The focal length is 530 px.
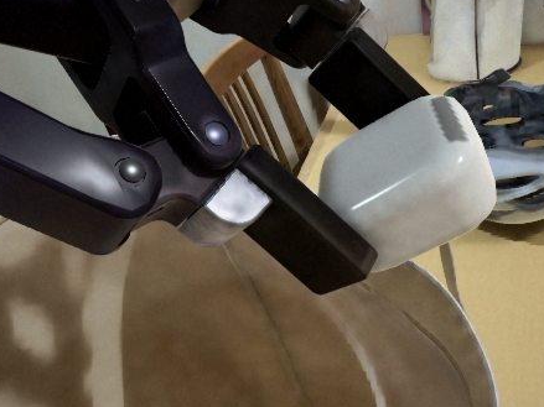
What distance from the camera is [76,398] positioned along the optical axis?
344 mm

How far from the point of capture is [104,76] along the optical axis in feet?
0.373

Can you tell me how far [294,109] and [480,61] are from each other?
0.474m

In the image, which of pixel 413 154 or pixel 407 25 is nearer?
pixel 413 154

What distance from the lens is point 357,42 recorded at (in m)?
0.137

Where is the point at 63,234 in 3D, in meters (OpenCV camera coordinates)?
(-0.041, 0.006, 0.106)

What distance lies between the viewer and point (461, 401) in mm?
167

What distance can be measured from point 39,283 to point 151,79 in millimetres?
263

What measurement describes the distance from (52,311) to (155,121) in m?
0.251

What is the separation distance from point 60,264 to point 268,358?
0.611 feet

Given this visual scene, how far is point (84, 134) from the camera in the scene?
9.3cm

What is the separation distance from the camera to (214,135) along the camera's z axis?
0.341 feet

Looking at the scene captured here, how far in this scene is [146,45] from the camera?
101mm

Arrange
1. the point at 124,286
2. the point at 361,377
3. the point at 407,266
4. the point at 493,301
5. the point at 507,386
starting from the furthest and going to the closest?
the point at 493,301 → the point at 507,386 → the point at 361,377 → the point at 124,286 → the point at 407,266

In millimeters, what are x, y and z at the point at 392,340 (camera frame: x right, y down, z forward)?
(46, 53, 206)

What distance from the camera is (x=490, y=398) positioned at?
136 mm

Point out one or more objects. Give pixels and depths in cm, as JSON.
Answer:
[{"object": "white case", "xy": [433, 197], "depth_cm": 11.1}]

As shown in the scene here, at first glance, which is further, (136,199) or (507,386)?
(507,386)
